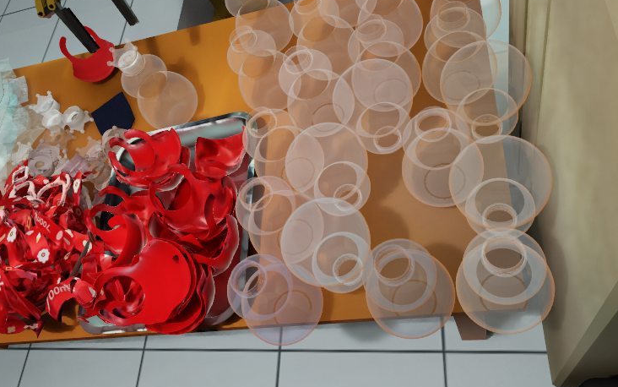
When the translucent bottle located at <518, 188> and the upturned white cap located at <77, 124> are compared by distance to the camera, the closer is the translucent bottle.
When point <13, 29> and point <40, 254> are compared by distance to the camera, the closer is point <40, 254>.
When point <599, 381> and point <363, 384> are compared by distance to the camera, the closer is point <599, 381>.
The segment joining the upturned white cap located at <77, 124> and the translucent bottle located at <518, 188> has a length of 78.8 centimetres.
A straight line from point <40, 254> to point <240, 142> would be 32.4 centimetres long.
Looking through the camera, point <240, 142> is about 78.3 centimetres away.
